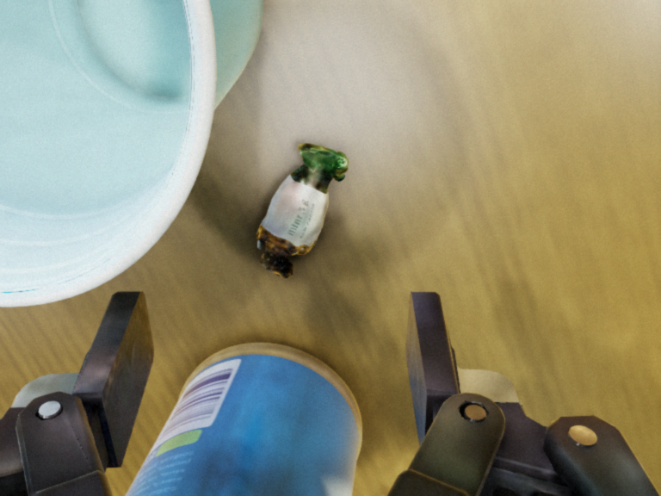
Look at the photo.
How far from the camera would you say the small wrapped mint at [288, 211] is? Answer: ~8.8 inches
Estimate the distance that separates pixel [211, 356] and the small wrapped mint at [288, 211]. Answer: ~2.9 inches
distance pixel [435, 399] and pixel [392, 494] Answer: ~1.3 inches
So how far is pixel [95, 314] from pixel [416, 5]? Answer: ~6.6 inches
